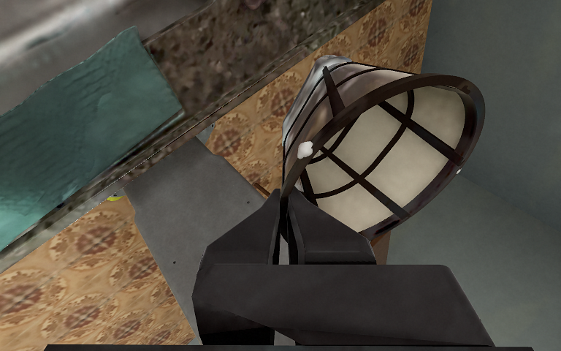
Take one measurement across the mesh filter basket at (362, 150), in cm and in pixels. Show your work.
Real span ≈ 10.7 cm
Edges: (283, 147), (470, 154)
Apparent span = sqrt((470 - 283)^2 + (154 - 147)^2) = 187 px
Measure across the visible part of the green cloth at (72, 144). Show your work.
Real span ≈ 11.8 cm
Edges: (32, 92), (97, 175)
Apparent span = sqrt((97 - 32)^2 + (175 - 92)^2) = 105 px
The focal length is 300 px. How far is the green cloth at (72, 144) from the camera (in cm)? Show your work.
Distance = focal length * real span / apparent span = 300 * 11.8 / 105 = 33.7 cm
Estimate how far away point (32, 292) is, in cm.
148.5
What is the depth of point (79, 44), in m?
0.383
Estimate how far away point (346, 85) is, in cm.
14.4
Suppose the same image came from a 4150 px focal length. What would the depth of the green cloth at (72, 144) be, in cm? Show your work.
Distance = focal length * real span / apparent span = 4150 * 11.8 / 105 = 466.4 cm
